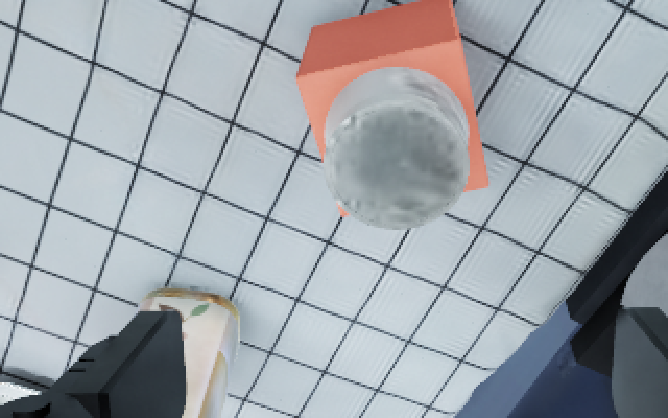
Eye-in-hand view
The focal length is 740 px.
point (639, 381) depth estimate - 12.8 cm
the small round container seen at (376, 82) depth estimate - 29.6 cm
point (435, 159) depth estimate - 29.0 cm
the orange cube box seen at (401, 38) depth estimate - 31.6 cm
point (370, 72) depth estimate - 30.5 cm
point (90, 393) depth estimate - 11.2 cm
